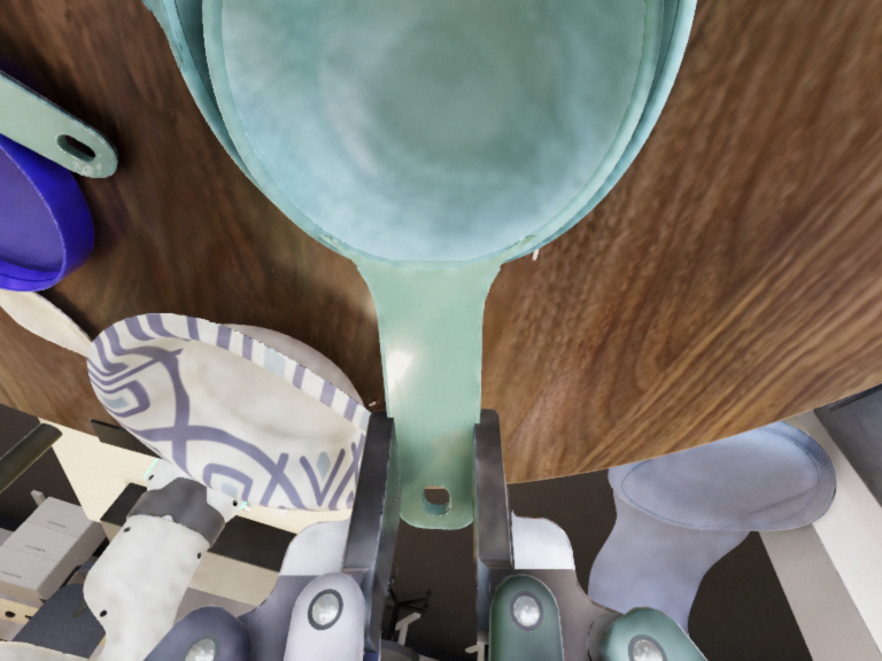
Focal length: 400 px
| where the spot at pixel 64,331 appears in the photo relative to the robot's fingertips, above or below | Above. |
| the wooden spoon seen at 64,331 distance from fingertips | 23.4 cm. |
